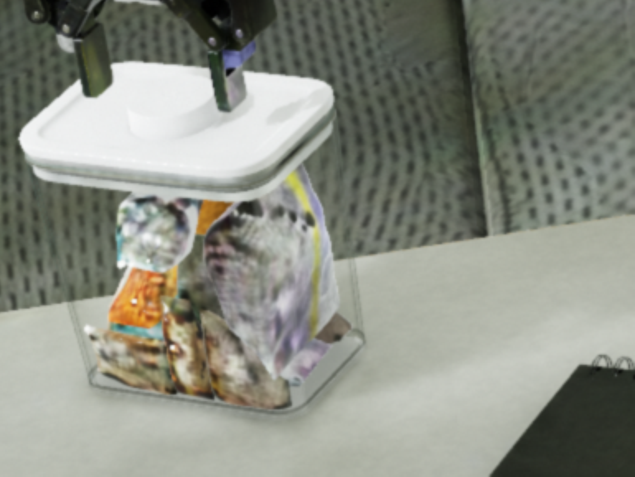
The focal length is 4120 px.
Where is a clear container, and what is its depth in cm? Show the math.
Pixel: (218, 268)
Opposite edges: (67, 302), (354, 258)
Apparent size = √((354 - 67)² + (302 - 258)²) = 290 px
Actual size ≈ 16.2 cm
Distance from the camera = focal length × actual size / apparent size = 4120 × 16.2 / 290 = 230.2 cm
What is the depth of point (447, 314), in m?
2.33
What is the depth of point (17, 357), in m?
2.38
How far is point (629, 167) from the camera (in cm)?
259.7
